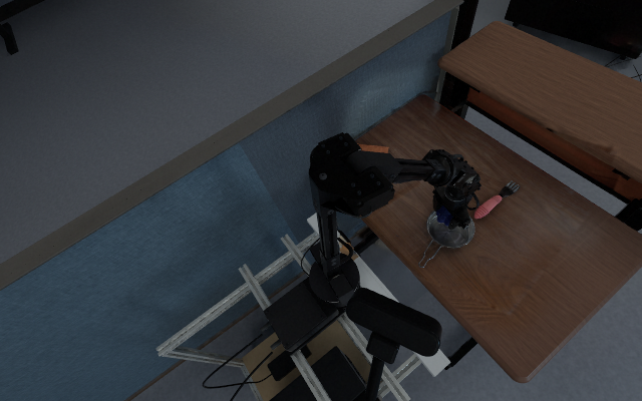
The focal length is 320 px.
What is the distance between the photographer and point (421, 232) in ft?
2.401

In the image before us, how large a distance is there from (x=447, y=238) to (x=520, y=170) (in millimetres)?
254

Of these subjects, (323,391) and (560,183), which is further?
(560,183)

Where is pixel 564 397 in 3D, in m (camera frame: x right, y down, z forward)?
(0.788, 0.639, 1.036)

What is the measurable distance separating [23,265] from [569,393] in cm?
152.0

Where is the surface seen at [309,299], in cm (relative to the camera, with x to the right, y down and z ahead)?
(-2.3, 19.4, 62.6)

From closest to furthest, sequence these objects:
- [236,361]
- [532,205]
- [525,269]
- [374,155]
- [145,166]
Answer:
[374,155] → [525,269] → [532,205] → [236,361] → [145,166]

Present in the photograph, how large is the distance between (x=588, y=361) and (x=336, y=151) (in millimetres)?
1270

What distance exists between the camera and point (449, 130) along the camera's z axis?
0.858m

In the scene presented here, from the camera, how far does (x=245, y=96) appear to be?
2.021 metres

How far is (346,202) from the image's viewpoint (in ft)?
1.204

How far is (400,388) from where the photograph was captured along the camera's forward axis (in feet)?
1.910

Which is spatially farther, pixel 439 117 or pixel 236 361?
pixel 236 361

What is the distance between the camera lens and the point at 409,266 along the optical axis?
70.3cm

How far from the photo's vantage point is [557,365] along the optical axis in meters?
1.081

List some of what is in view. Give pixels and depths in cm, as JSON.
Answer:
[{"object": "silver metal pan", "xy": [449, 241], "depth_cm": 71.0}, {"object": "fork", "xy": [485, 211], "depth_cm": 71.5}]

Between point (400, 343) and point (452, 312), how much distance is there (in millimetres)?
409

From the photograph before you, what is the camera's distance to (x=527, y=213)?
0.713m
